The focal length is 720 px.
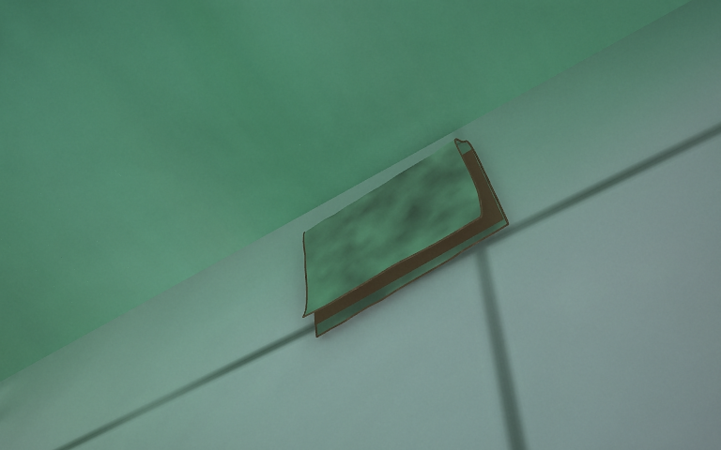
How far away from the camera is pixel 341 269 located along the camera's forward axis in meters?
0.228

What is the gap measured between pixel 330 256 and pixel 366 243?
0.047 ft

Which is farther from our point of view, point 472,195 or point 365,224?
point 365,224

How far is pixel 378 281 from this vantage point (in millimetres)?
218

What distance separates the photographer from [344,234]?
0.242 m

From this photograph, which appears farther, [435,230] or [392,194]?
[392,194]

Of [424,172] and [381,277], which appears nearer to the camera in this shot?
[381,277]

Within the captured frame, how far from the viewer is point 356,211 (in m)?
0.248

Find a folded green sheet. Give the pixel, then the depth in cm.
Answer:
[339,254], 23.6 cm

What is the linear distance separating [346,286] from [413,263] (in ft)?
0.071

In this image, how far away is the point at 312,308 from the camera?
220 mm

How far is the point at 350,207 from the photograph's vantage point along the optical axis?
0.826ft

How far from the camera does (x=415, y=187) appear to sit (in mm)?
237

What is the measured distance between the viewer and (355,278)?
219 mm

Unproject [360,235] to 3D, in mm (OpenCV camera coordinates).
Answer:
(0, 4, 236)

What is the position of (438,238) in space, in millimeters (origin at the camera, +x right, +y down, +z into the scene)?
(23, 4, 208)

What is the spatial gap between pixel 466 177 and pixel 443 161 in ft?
0.050

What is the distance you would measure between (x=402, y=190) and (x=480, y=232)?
0.040 meters
